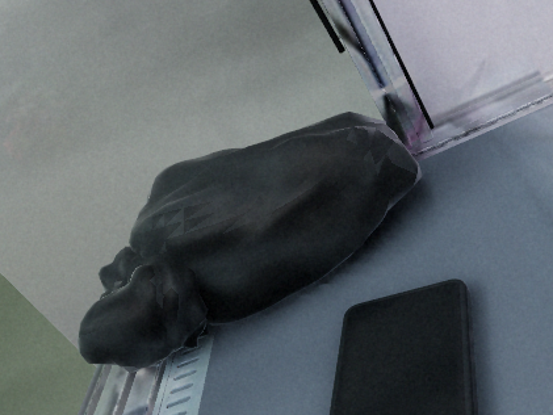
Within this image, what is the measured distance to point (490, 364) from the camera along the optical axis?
312 mm

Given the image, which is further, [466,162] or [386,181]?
[466,162]

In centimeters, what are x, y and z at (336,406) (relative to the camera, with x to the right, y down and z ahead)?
(3.2, 10.5, 32.9)

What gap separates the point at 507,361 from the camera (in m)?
0.308

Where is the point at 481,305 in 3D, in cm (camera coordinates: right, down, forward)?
(11.4, 5.5, 34.6)

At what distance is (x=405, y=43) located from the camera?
0.521m

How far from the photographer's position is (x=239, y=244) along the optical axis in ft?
1.364

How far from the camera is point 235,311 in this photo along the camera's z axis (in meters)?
0.439

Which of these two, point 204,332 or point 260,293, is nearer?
point 260,293

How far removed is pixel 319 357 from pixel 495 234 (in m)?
0.133

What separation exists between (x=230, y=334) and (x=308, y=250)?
90mm

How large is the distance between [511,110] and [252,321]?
0.850 feet

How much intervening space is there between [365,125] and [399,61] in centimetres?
8.4

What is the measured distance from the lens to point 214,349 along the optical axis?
0.444 m

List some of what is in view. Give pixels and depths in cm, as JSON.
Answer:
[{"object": "black bag", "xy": [248, 214], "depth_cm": 41.5}]

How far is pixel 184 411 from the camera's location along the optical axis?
413 millimetres

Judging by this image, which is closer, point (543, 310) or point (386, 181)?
point (543, 310)

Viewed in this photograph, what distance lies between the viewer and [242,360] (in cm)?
41.9
